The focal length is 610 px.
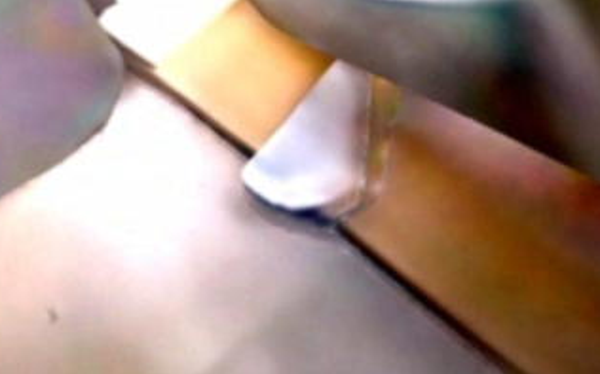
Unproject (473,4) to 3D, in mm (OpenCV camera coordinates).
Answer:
(143, -148, 508)

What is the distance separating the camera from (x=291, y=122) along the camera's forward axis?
0.620 meters

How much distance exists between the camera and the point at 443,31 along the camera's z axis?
1.769 feet

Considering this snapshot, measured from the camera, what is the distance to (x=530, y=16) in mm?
478

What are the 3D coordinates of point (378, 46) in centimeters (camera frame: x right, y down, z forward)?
(7.5, -13.2, 58.6)

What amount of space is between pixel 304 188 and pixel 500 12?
9.13 inches

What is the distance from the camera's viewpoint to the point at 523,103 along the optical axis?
20.56 inches

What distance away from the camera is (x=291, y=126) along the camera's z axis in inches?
24.34

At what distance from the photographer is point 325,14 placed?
602 mm

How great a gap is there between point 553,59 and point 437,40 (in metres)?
0.104

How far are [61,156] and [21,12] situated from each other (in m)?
0.198

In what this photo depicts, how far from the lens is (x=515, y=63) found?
0.508m

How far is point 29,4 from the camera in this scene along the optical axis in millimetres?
722
